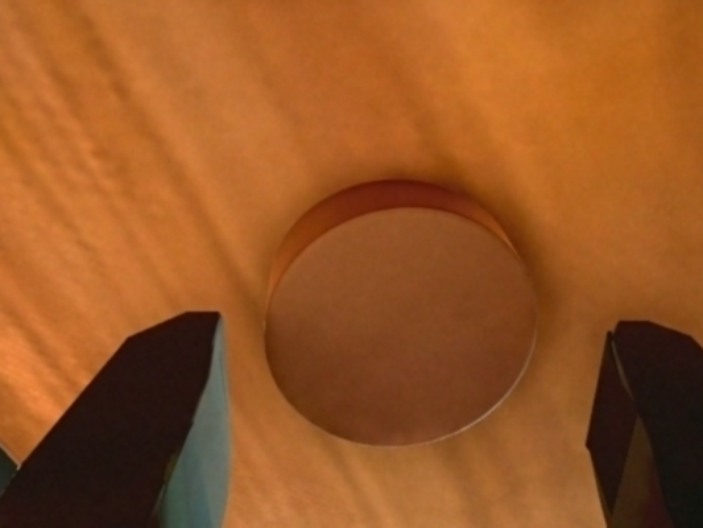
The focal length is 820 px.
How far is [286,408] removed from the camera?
14.9 centimetres

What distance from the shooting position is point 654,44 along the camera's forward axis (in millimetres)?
112

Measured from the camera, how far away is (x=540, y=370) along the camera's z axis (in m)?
0.144

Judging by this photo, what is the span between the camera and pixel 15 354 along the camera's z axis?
142 millimetres

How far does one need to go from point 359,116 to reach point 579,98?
0.104ft

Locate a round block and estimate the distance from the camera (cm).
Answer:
[364,331], 11.9 cm

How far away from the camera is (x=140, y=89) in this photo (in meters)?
0.116

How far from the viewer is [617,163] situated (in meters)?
0.122

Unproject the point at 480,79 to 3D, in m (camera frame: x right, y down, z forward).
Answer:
(0.018, -0.026, 0.115)

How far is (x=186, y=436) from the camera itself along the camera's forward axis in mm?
89

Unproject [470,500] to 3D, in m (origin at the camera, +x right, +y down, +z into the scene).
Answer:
(0.024, 0.047, 0.163)

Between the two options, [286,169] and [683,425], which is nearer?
[683,425]

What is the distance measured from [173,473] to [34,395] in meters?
0.074

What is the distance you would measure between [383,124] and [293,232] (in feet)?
0.069

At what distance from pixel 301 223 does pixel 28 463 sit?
0.053 m

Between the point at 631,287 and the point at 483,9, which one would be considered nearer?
the point at 483,9

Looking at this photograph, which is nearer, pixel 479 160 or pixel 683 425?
pixel 683 425

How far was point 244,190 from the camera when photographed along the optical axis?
0.125 meters
